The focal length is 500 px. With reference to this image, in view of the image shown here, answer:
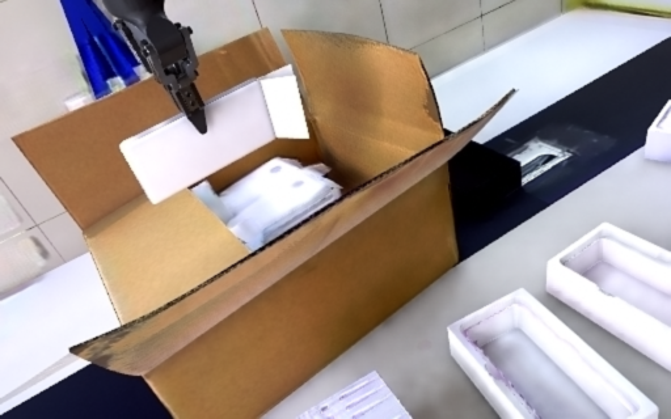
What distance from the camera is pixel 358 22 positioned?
1001mm

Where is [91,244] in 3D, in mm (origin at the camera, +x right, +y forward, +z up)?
(-312, 637, -44)

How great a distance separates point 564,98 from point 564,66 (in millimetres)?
150

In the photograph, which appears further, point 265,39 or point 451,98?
point 451,98

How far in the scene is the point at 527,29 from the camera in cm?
122.2

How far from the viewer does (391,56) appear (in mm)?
551

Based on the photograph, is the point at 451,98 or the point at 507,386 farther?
the point at 451,98

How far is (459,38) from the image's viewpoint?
1.136 meters

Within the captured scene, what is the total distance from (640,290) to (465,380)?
221 millimetres

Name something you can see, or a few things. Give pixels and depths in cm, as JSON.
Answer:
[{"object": "white rectangular package", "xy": [230, 191], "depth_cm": 74.5}, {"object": "white box", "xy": [602, 259], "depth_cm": 59.5}]

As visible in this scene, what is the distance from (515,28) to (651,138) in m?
0.598

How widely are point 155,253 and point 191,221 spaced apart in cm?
5.5

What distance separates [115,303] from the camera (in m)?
0.528

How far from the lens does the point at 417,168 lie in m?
0.427

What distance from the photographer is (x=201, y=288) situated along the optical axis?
0.327 metres

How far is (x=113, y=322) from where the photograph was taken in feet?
2.449

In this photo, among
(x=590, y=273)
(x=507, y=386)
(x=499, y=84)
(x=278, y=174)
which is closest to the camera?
(x=507, y=386)

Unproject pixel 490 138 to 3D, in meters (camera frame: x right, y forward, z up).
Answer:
(0.275, 0.885, 0.127)
